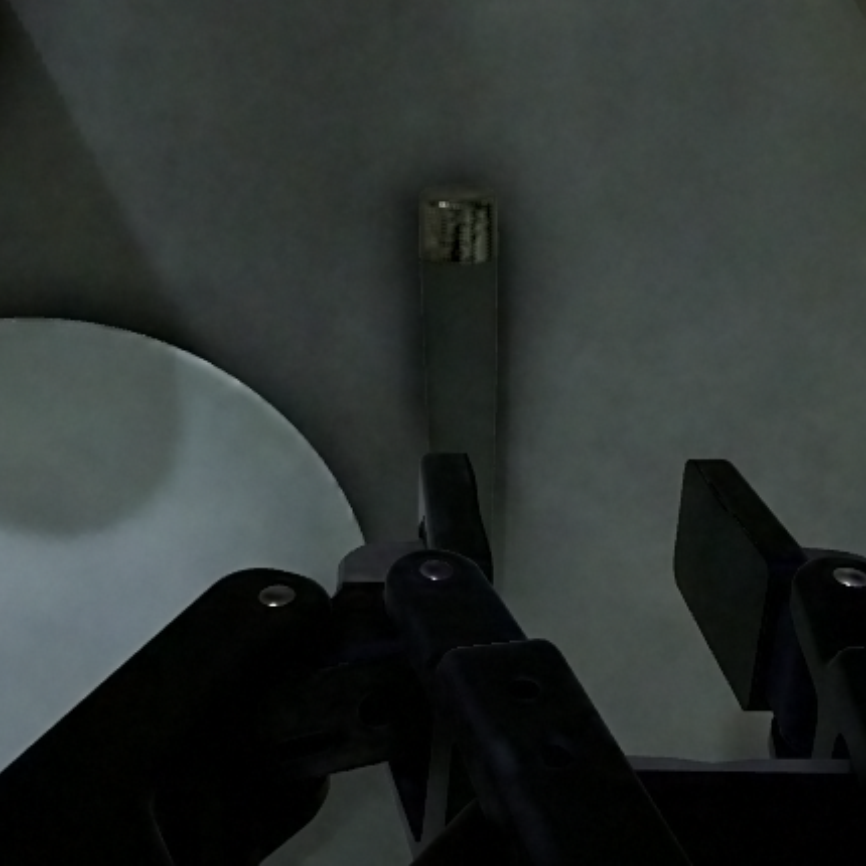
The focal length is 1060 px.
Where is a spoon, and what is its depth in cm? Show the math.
Position in the image: (448, 345)
Endpoints: (425, 366), (497, 366)
Apparent span = 497 - 425 = 72 px
Actual span ≈ 1.5 cm
Distance from the camera = focal length * actual span / apparent span = 1060 * 1.5 / 72 = 22.1 cm
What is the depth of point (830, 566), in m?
0.127
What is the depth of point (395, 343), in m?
0.233
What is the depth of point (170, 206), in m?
0.221
